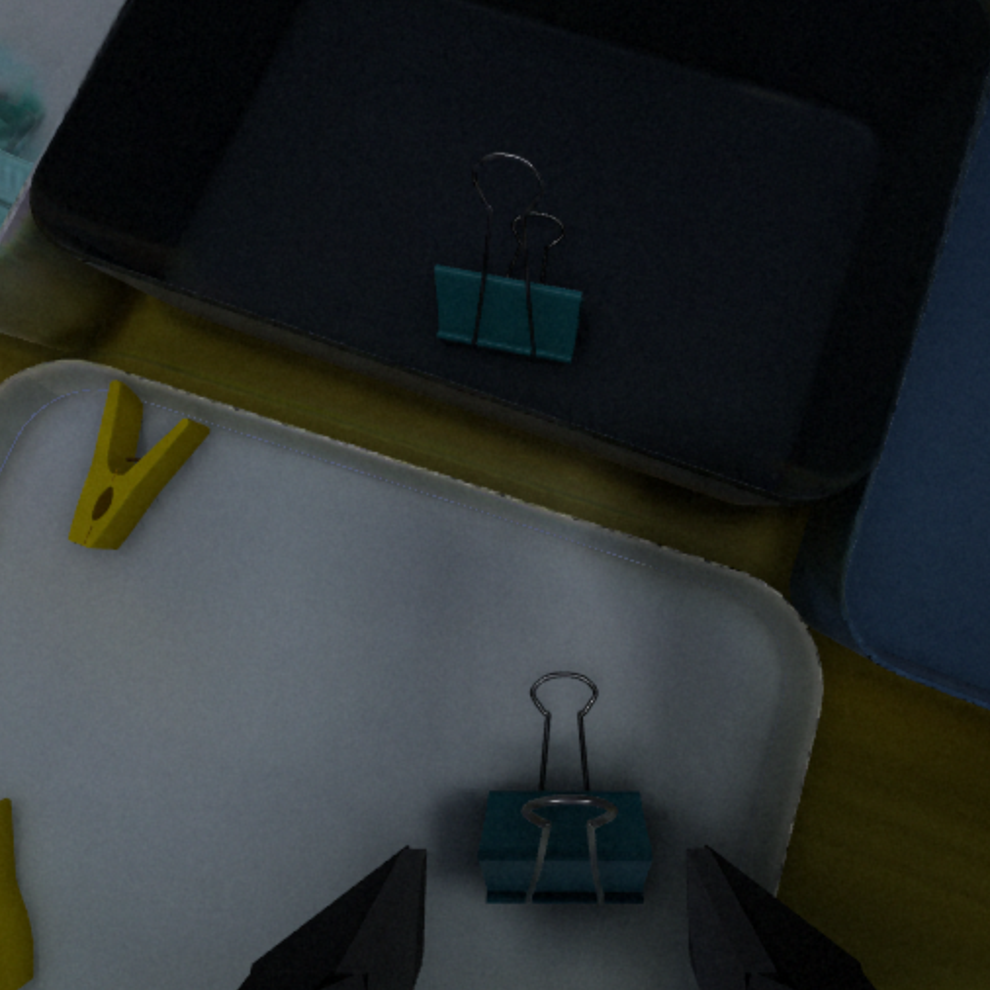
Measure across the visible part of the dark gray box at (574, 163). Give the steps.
Real size ≈ 28.1 cm
Endpoints: (111, 34), (935, 265)
Size in the image = √((935 - 111)² + (265 - 34)²) = 856 px
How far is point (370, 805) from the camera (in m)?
0.149
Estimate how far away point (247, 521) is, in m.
0.162
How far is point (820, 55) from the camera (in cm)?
16.9
